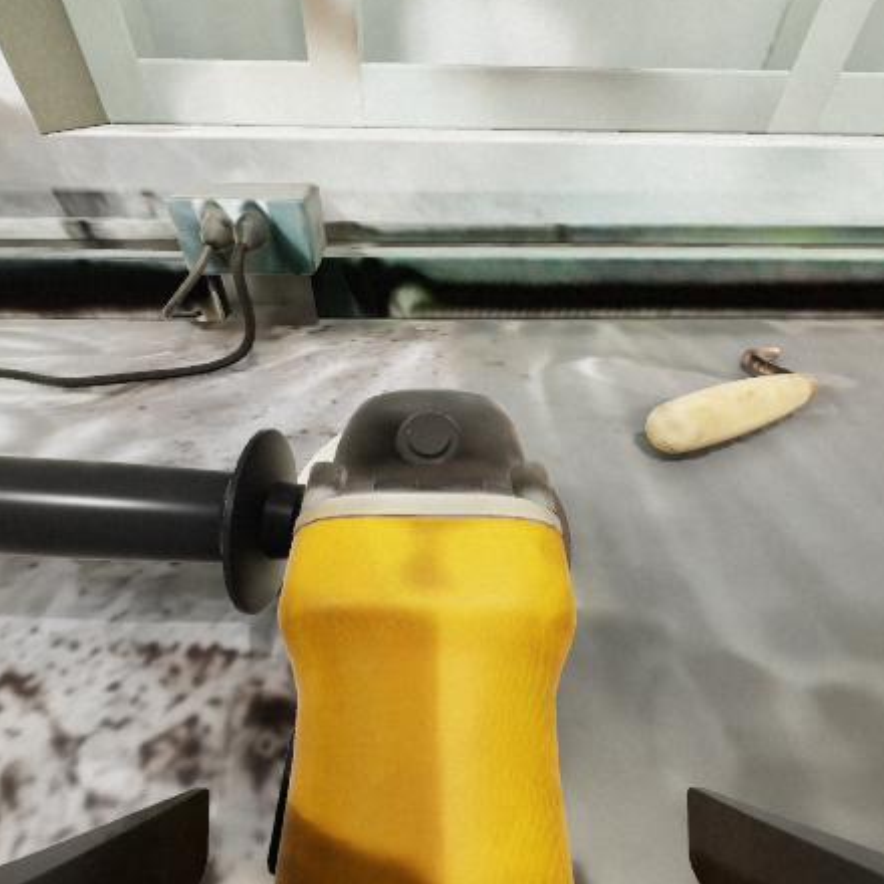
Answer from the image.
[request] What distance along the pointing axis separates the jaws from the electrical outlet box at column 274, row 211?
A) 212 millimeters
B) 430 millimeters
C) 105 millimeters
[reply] A) 212 millimeters
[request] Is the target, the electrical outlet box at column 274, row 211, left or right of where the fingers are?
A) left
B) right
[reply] A) left
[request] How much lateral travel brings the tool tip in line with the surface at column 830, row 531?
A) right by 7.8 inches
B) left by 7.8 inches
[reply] A) right by 7.8 inches
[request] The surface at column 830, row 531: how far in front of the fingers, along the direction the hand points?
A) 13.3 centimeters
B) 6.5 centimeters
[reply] A) 13.3 centimeters
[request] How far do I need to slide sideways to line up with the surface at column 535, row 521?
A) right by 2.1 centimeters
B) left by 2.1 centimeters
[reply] A) right by 2.1 centimeters
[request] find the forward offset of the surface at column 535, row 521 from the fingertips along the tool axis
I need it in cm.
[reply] 1.5 centimeters
